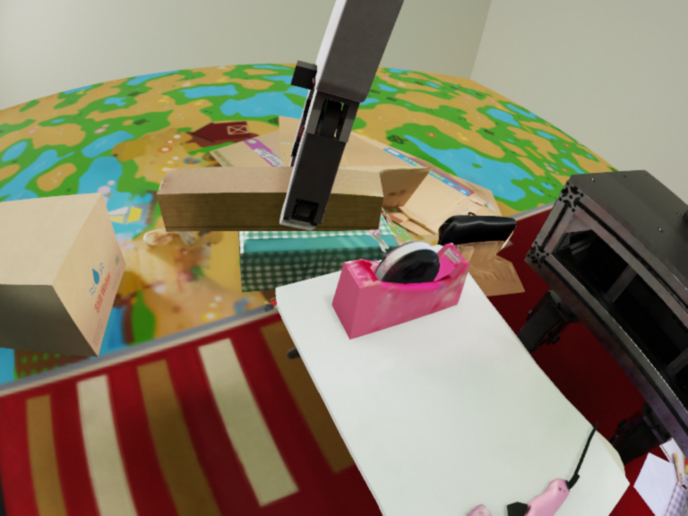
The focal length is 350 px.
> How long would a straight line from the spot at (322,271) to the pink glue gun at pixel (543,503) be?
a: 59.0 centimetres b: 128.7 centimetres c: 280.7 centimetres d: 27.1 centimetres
a
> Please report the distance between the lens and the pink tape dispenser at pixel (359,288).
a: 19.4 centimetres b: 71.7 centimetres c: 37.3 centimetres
c
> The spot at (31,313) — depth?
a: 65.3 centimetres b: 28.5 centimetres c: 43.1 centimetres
c
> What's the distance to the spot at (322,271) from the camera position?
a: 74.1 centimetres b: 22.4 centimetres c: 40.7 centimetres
a
